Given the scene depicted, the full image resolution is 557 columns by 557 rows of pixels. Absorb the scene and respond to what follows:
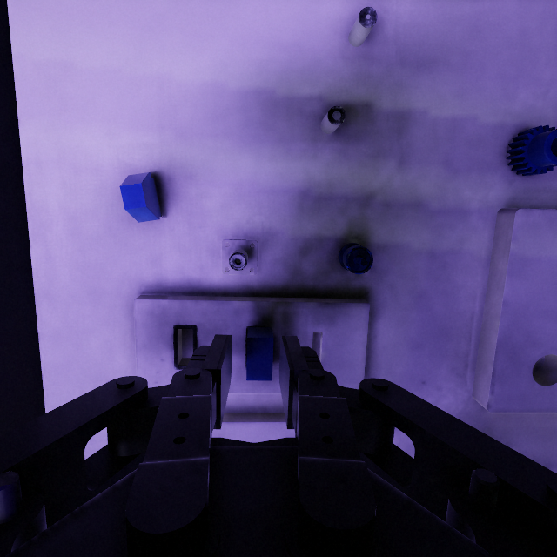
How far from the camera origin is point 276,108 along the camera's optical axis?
0.171 meters

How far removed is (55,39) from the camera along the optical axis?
0.161m

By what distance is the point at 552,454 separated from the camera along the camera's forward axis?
0.214 metres

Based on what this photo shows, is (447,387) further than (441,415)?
Yes

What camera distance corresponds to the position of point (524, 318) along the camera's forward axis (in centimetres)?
18.3

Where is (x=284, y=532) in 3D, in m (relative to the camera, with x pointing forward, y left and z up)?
(0.061, -0.001, -0.042)

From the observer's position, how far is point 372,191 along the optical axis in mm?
181

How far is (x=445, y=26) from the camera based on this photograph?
168mm

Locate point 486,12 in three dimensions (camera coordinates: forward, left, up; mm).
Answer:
(168, -96, 123)

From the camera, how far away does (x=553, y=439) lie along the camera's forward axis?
0.212 m

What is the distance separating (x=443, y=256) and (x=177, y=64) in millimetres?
158

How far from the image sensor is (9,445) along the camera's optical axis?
0.078m

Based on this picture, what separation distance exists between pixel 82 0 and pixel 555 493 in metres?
0.231

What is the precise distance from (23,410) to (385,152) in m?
0.234

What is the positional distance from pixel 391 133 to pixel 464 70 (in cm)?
4.4

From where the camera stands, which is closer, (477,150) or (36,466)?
(36,466)

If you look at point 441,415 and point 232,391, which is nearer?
point 441,415
